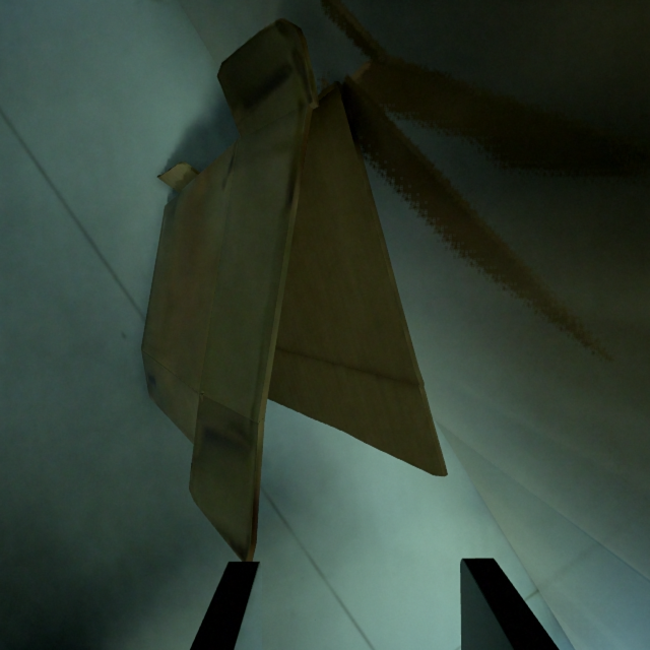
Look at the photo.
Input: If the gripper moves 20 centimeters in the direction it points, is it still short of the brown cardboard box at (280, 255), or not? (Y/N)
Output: N
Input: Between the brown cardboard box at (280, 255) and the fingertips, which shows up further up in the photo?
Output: the brown cardboard box at (280, 255)
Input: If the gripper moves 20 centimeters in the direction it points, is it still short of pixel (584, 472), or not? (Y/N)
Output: N
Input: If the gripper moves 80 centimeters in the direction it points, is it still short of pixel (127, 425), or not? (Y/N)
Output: N
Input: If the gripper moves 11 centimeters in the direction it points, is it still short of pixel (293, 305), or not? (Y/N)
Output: Y
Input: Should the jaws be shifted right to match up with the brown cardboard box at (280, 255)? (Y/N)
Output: N
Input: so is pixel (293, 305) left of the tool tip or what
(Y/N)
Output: Y
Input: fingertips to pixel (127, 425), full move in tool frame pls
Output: 18.9 centimeters left; 2.6 centimeters down; 37.3 centimeters forward
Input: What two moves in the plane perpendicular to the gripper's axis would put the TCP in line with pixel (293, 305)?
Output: 2.8 centimeters left; 7.6 centimeters up
